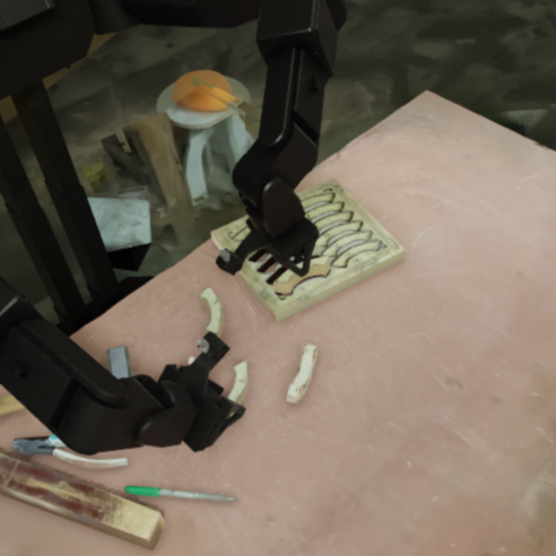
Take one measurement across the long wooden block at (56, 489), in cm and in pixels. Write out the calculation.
True span ≈ 4.9 cm
Edges: (48, 512), (62, 475)
Span in the image = √((62 - 48)² + (512 - 475)²) = 40 px
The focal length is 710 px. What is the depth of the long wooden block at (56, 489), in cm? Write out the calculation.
Depth = focal length × true span / span in the image = 710 × 4.9 / 40 = 87.0 cm
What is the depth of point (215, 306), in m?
1.060
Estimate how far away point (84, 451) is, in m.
0.753
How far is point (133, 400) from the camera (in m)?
0.774
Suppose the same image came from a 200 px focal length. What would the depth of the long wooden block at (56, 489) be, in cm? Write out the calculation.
Depth = focal length × true span / span in the image = 200 × 4.9 / 40 = 24.5 cm
